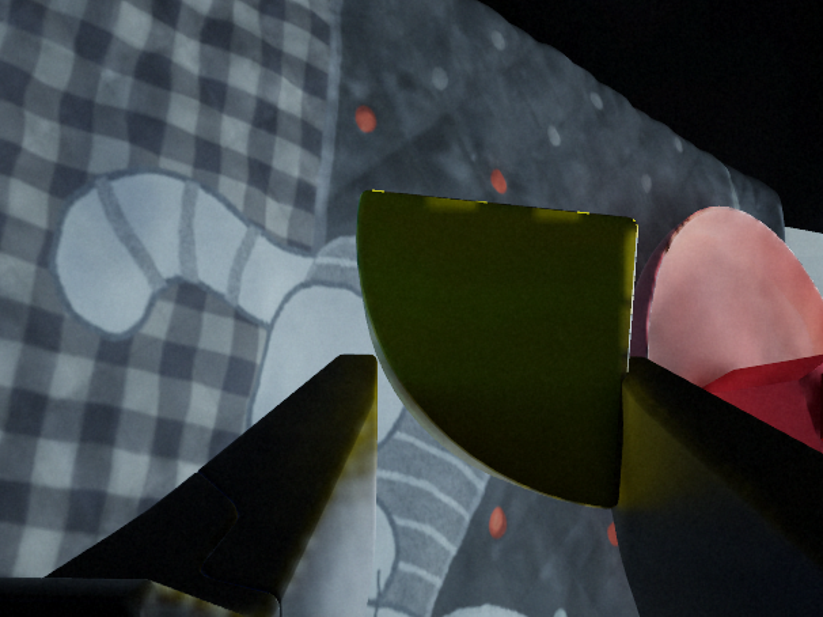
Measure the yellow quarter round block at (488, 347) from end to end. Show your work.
Real size ≈ 2.6 cm
Edge pixels: (480, 470), (498, 204)
Size in pixels = √((498 − 480)² + (470 − 204)²) = 267 px
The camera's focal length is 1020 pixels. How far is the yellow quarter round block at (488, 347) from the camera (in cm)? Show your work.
Depth = focal length × real size ÷ size in pixels = 1020 × 2.6 ÷ 267 = 9.9 cm
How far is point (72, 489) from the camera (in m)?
0.25
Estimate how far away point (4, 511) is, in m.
0.23
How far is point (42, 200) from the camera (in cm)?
26.2
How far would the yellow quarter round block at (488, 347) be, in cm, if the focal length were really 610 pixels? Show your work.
Depth = focal length × real size ÷ size in pixels = 610 × 2.6 ÷ 267 = 5.9 cm
